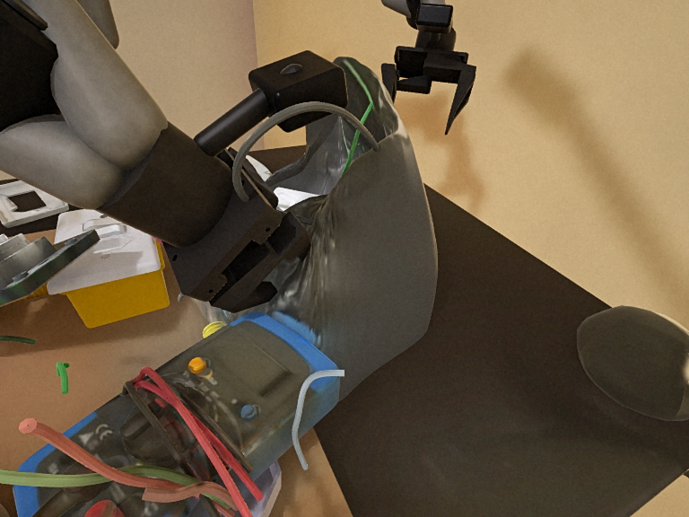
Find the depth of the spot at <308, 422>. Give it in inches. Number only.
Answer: 7.7
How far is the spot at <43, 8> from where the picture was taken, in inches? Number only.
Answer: 5.6
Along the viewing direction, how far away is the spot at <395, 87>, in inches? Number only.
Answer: 21.7
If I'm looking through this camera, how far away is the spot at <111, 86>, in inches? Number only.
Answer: 6.0
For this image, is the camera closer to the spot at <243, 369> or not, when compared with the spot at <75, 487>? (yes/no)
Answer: No.
